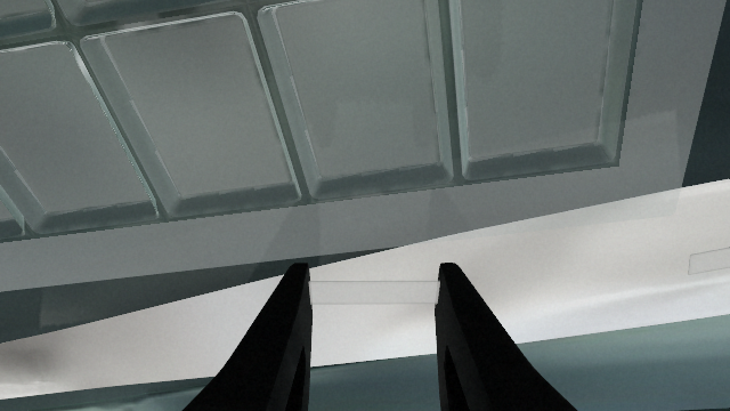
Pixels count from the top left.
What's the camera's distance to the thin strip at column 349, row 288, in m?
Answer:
Approximately 0.107 meters
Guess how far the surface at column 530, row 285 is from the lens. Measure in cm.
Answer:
Approximately 13.3 centimeters
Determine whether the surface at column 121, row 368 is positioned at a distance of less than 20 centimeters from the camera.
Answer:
Yes
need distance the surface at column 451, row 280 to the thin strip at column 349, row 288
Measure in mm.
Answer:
Approximately 20 millimeters
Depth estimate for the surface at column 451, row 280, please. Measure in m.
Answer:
Approximately 0.098 meters
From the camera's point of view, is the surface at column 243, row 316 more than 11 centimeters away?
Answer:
Yes
